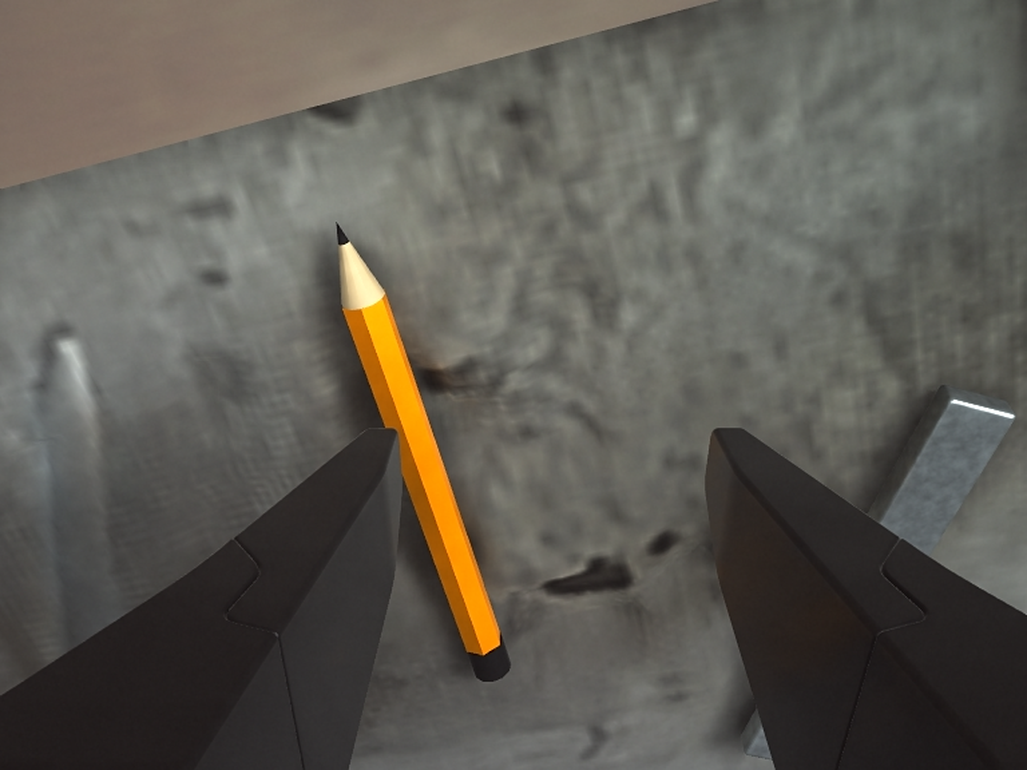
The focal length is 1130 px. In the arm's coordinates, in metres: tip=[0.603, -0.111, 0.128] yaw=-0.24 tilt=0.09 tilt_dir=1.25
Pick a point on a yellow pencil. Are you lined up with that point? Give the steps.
Yellow pencil: pixel (429, 497)
Spot straight below the gripper: (541, 252)
Offset right in the image ~ -0.022 m
Offset up in the image ~ -0.046 m
Image right, in the arm's axes = (cos(yaw), sin(yaw)) = (cos(-0.24), sin(-0.24)) = (0.971, -0.238)
Image up, in the arm's axes = (-sin(yaw), cos(yaw)) = (0.238, 0.971)
Move = offset right * image right + offset up * image up = -0.022 * (0.971, -0.238) + (-0.046) * (0.238, 0.971) = (-0.032, -0.039) m
New position = tip + move = (0.603, -0.111) + (-0.032, -0.039) = (0.571, -0.150) m
Length of the move = sqrt((-0.032)**2 + (-0.039)**2) = 0.050 m
Lined up (within 0.02 m)? 0.050 >= 0.02, so no
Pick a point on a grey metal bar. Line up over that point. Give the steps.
Grey metal bar: pixel (915, 488)
Spot straight below the gripper: (541, 252)
Offset right in the image ~ 0.072 m
Offset up in the image ~ -0.046 m
Image right, in the arm's axes = (cos(yaw), sin(yaw)) = (cos(-0.24), sin(-0.24)) = (0.971, -0.238)
Image up, in the arm's axes = (-sin(yaw), cos(yaw)) = (0.238, 0.971)
Move = offset right * image right + offset up * image up = 0.072 * (0.971, -0.238) + (-0.046) * (0.238, 0.971) = (0.059, -0.062) m
New position = tip + move = (0.603, -0.111) + (0.059, -0.062) = (0.662, -0.173) m
Length of the move = sqrt(0.059**2 + (-0.062)**2) = 0.086 m
Lined up already (within 0.02 m)? 0.086 >= 0.02, so no
